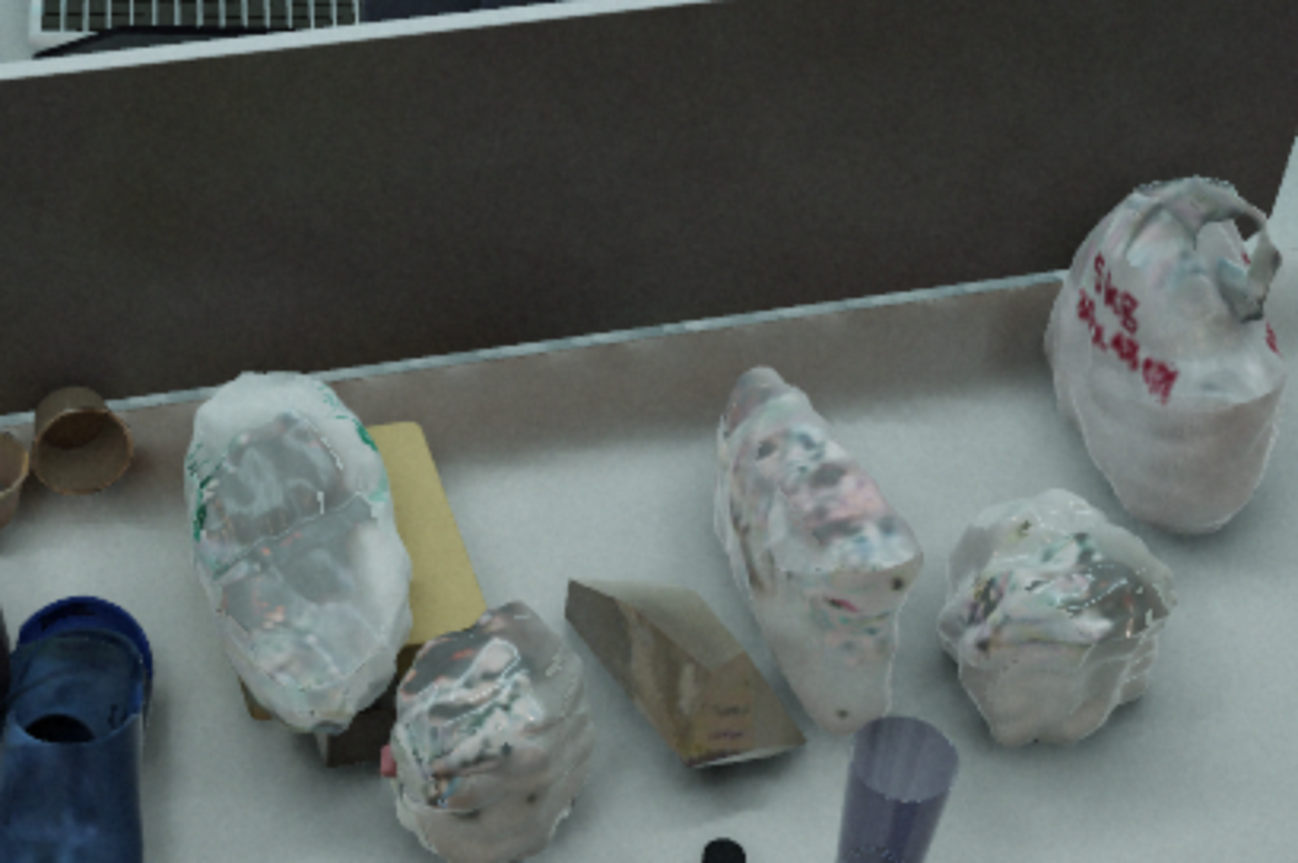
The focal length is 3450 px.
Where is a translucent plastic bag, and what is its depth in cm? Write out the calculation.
Position in the image: (471, 718)
Opposite edges: (469, 626), (512, 862)
Size in pixels = √((512 − 469)² + (862 − 626)²) = 240 px
Physical size ≈ 15.9 cm
Distance from the camera = focal length × physical size ÷ size in pixels = 3450 × 15.9 ÷ 240 = 228.6 cm
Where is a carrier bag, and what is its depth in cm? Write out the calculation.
Position in the image: (1198, 331)
Opposite edges: (1155, 181), (1176, 532)
Size in pixels = √((1176 − 1155)² + (532 − 181)²) = 352 px
Physical size ≈ 26.0 cm
Distance from the camera = focal length × physical size ÷ size in pixels = 3450 × 26.0 ÷ 352 = 254.8 cm
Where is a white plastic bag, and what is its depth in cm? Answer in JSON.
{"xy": [788, 537], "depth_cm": 235.7}
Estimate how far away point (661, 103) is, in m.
2.490
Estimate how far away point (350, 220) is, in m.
2.483
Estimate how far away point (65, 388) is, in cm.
249.9
